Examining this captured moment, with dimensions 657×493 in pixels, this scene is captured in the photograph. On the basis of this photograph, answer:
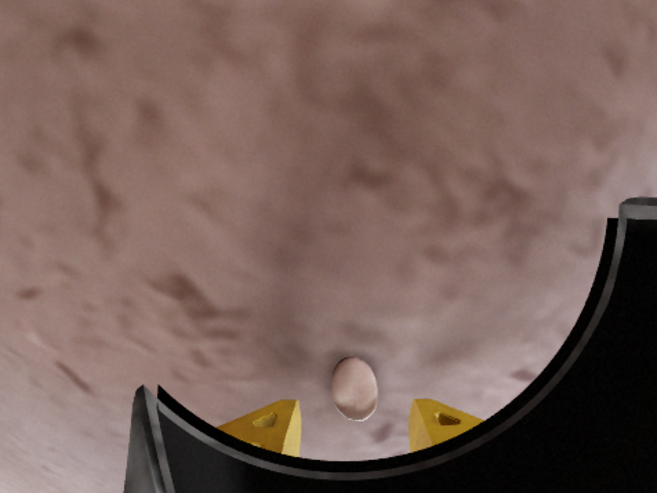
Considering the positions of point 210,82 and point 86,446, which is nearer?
point 210,82

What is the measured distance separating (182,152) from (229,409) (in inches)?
3.33

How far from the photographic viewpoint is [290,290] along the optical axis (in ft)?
0.33

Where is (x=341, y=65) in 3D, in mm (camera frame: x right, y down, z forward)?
(2, -34, 73)

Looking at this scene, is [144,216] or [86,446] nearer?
[144,216]

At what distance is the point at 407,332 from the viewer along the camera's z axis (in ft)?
0.34

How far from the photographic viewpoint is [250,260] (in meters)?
0.10

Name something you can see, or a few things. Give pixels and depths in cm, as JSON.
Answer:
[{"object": "small pinkish oval disc", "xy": [362, 394], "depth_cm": 11.2}]

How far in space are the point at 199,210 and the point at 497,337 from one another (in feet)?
0.28

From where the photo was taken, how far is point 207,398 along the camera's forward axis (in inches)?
4.81

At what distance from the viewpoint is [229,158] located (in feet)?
0.27

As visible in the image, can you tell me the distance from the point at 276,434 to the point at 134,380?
6.2 centimetres

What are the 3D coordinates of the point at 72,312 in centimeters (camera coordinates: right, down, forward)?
(-7.8, 2.0, 10.7)

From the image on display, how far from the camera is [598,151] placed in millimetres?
78

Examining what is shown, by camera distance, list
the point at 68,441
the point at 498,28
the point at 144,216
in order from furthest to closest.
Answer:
the point at 68,441
the point at 144,216
the point at 498,28

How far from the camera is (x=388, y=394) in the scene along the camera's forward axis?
11.8cm

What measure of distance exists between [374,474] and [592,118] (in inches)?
3.54

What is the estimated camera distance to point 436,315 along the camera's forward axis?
102mm
